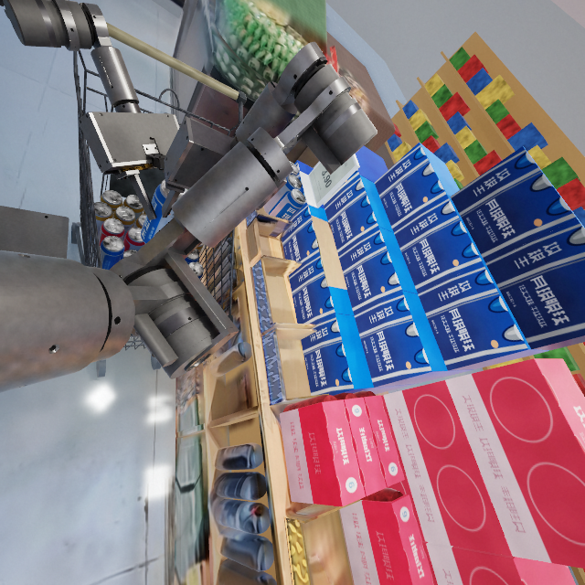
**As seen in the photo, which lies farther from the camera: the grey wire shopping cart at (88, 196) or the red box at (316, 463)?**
the grey wire shopping cart

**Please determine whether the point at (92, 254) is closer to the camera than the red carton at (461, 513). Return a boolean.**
false

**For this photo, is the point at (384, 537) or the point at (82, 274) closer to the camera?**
the point at (82, 274)

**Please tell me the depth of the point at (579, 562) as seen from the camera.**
roughly 436 mm

